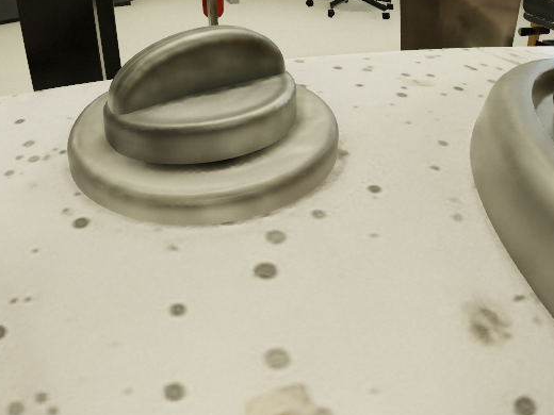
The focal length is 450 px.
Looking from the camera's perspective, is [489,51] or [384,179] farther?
[489,51]

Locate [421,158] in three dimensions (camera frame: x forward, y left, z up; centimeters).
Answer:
(8.4, -2.8, 0.9)

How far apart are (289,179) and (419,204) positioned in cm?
2.2

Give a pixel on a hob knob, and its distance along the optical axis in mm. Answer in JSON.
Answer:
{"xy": [228, 101], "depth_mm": 73}

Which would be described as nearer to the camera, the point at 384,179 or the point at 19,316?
the point at 19,316

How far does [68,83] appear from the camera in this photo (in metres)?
0.38

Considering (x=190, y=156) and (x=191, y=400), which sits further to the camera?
(x=190, y=156)

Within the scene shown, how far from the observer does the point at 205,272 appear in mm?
58

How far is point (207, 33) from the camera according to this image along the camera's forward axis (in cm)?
7.3

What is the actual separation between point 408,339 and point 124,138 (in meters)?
0.05

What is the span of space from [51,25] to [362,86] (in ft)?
1.14

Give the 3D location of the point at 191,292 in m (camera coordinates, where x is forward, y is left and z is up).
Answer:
(0.055, 0.011, -0.011)

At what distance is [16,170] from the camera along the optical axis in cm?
7.6

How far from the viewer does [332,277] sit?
5.8 centimetres

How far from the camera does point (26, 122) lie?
94 mm

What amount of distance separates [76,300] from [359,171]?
2.04 inches

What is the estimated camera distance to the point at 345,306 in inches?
2.14

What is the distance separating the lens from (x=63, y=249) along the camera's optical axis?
0.06 m
